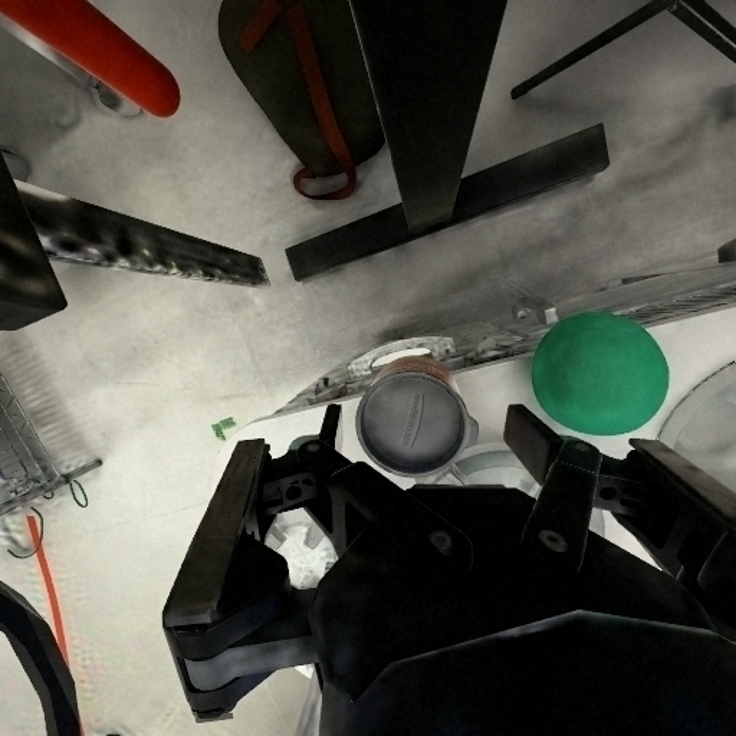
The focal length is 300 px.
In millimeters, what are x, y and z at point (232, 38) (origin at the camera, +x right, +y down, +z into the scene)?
(-251, -609, 551)

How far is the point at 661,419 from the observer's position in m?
0.199

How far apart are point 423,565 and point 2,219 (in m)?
0.116

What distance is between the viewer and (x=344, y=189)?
0.610 m

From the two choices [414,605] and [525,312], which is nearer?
[414,605]

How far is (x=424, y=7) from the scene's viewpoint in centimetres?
14.7

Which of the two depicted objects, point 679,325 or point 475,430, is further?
point 679,325

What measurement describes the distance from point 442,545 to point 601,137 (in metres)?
0.708

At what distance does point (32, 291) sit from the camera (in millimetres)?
64

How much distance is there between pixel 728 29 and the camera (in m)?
0.395

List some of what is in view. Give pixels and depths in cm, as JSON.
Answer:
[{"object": "green ball", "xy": [578, 365], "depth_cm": 15.4}, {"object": "tin can", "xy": [414, 367], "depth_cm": 17.7}]

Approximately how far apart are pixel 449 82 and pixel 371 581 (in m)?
0.283

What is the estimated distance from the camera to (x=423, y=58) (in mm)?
177

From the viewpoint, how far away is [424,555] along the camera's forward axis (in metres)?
0.066

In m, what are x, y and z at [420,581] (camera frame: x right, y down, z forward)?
(0.011, 0.047, 0.065)

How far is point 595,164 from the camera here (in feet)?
1.658

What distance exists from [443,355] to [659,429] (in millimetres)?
176
